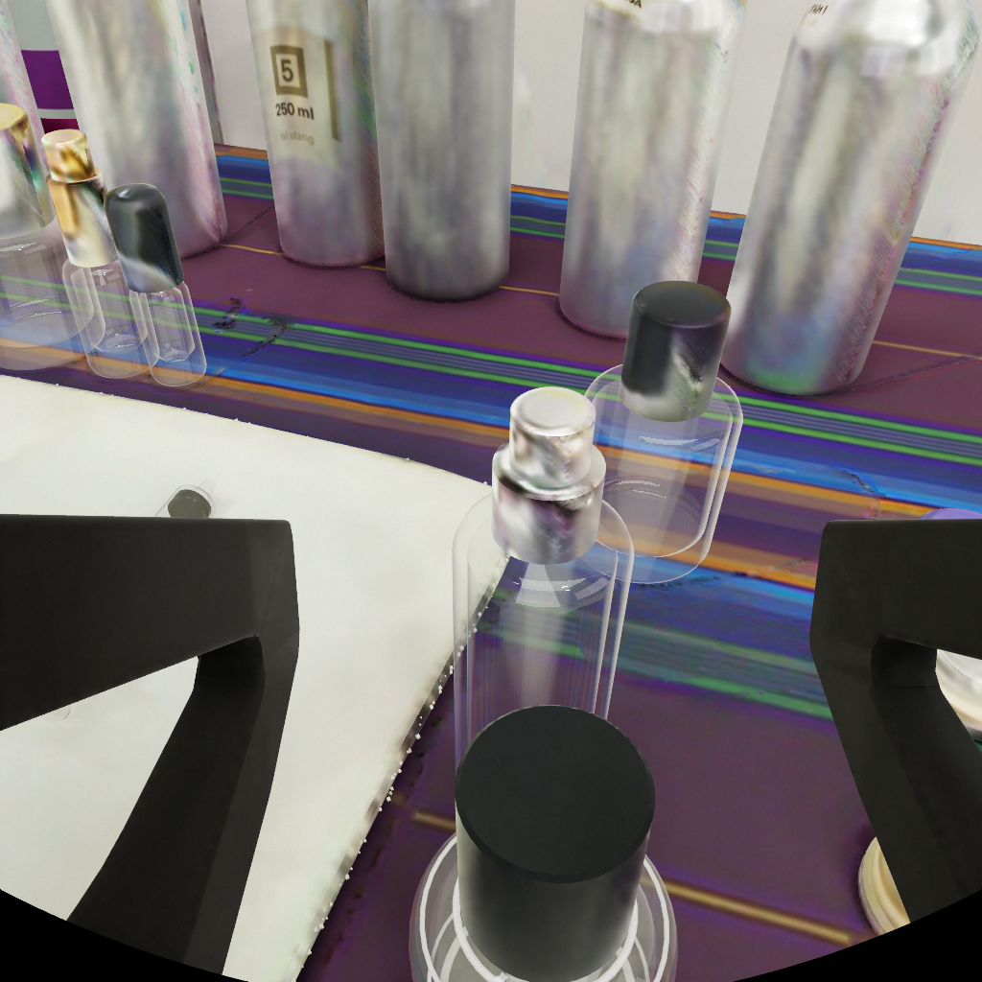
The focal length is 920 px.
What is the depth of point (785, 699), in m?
0.225
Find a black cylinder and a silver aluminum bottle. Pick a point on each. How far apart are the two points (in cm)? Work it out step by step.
Black cylinder: at (549, 919), depth: about 12.3 cm
Silver aluminum bottle: at (445, 55), depth: about 31.7 cm
Difference in the image plane: about 20.9 cm
Depth difference = 31.7 - 12.3 = 19.4 cm
Straight-line distance = sqrt(difference in the image plane^2 + depth difference^2) = sqrt(20.9^2 + 19.4^2) = 28.5 cm
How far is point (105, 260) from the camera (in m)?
0.308
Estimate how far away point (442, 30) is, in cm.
31.2
